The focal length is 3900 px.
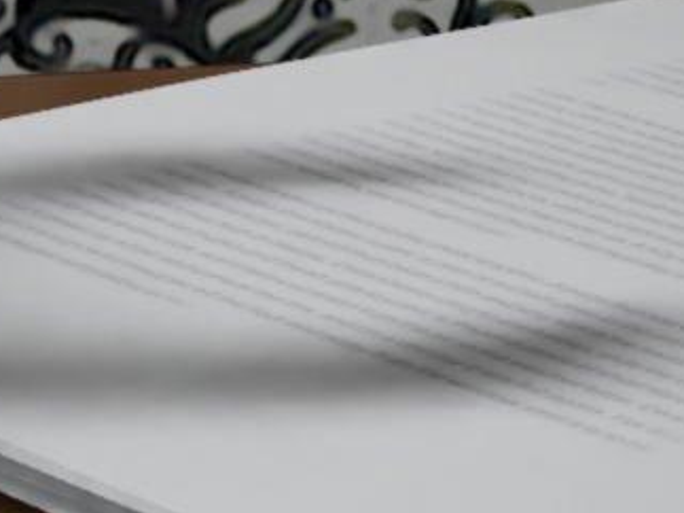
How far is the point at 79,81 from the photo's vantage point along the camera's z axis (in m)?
0.69

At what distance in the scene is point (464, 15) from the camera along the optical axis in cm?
82.0

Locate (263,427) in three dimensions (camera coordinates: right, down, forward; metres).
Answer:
(-0.010, 0.022, 0.495)

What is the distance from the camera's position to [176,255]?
1.854 feet

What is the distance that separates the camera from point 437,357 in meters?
0.53

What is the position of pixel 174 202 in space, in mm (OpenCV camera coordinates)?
(-25, -8, 592)

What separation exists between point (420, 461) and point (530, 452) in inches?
0.59

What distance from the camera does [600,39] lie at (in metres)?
0.71

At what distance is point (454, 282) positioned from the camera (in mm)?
560

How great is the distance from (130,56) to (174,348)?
0.28 metres

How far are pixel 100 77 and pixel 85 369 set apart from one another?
0.19 meters

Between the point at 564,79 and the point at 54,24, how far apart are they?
0.14 m

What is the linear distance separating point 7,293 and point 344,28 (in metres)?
0.28

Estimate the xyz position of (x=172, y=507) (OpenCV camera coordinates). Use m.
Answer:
(-0.020, 0.030, 0.465)

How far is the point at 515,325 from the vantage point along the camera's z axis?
0.54 metres

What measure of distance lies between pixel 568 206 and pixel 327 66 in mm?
90

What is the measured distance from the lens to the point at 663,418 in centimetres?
50.7

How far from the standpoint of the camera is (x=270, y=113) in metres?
0.65
